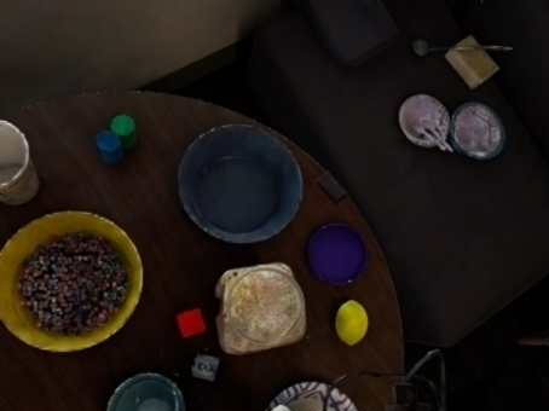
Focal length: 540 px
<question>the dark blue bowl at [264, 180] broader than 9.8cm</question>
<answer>Yes.</answer>
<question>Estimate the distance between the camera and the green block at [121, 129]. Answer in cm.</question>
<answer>74.7cm.</answer>
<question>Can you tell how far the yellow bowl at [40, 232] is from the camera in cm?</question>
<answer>70.4cm.</answer>
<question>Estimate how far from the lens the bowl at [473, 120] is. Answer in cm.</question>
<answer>171.5cm.</answer>
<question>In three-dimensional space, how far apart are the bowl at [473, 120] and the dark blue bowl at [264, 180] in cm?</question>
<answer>108.4cm.</answer>
